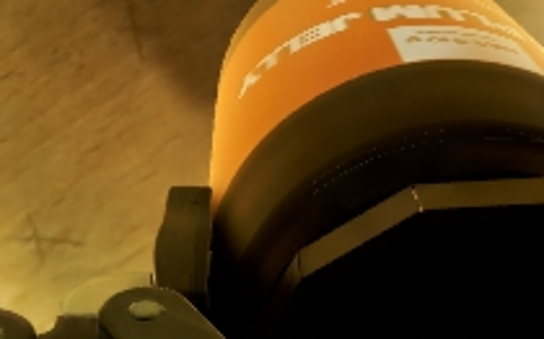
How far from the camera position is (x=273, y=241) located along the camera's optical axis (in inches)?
5.09

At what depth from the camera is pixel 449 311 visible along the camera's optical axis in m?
0.124

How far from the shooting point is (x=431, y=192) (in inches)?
4.50

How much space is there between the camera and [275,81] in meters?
0.160

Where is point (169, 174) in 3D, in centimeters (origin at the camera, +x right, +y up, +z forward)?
(-2.8, -0.1, 26.8)

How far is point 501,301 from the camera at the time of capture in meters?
0.123

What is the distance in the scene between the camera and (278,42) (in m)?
0.178

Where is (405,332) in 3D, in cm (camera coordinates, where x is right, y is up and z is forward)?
(1.6, -2.0, 12.5)

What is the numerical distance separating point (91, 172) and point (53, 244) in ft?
0.081

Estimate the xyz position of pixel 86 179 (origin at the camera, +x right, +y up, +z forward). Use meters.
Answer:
(-0.051, -0.003, 0.268)

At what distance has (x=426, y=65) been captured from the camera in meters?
0.138

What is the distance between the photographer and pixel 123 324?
11.3 cm

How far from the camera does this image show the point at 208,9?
252 millimetres
